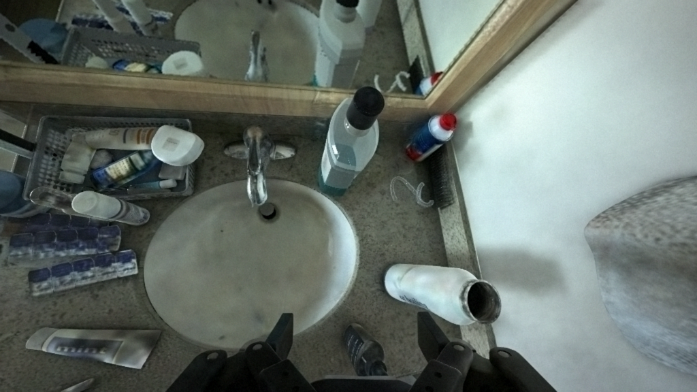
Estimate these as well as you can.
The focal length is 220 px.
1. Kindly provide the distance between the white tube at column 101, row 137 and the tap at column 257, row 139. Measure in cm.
~28.9 cm
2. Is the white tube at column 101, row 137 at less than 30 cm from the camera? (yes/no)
no
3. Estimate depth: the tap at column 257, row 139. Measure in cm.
~41.0 cm
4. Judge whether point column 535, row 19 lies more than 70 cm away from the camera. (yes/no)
no
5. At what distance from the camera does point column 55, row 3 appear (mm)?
~254 mm
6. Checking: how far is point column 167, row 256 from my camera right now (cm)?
~47.7 cm
